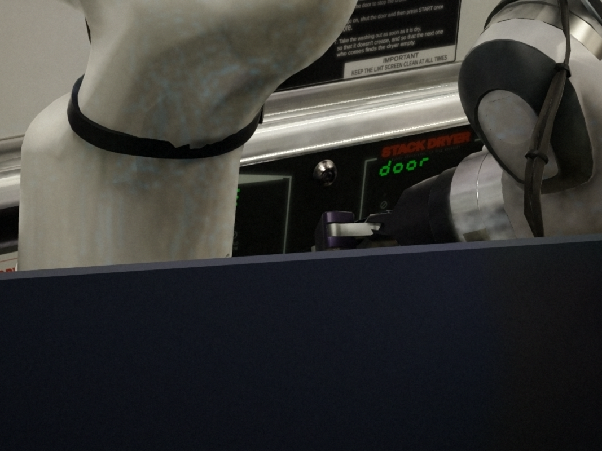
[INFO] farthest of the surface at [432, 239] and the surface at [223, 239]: the surface at [432, 239]
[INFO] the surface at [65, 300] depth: 102.9 cm
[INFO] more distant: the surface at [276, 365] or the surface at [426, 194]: the surface at [426, 194]
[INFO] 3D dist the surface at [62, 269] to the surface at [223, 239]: 37.2 cm
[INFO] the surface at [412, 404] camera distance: 107.1 cm
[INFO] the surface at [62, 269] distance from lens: 103.4 cm
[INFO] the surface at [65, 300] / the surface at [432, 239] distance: 90.0 cm
